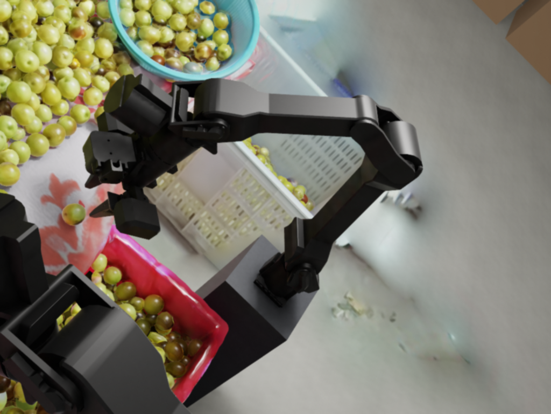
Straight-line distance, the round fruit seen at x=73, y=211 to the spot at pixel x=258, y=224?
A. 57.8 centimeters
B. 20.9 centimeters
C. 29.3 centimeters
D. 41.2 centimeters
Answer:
A
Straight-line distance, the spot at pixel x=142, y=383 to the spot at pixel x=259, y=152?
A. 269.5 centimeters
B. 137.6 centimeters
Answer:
B
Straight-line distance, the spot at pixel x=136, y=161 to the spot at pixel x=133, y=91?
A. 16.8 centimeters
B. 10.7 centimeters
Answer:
B
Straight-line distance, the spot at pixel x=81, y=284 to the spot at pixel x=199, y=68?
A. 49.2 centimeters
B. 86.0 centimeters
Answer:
B
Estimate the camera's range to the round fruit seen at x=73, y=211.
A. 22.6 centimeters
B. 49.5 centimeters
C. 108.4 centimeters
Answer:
C
